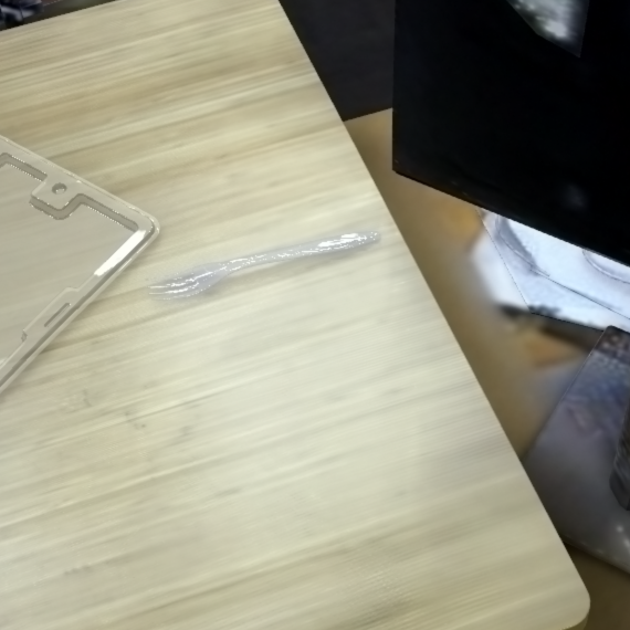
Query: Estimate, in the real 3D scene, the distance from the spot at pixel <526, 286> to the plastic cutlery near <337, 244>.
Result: 0.256 meters
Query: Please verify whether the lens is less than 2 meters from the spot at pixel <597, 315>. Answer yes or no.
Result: yes
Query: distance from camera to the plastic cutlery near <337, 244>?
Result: 1.121 meters
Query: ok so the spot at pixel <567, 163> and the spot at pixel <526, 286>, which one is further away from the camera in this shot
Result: the spot at pixel <526, 286>
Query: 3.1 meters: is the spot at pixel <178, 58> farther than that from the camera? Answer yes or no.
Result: no
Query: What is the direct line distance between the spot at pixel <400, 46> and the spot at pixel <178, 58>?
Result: 0.277 meters
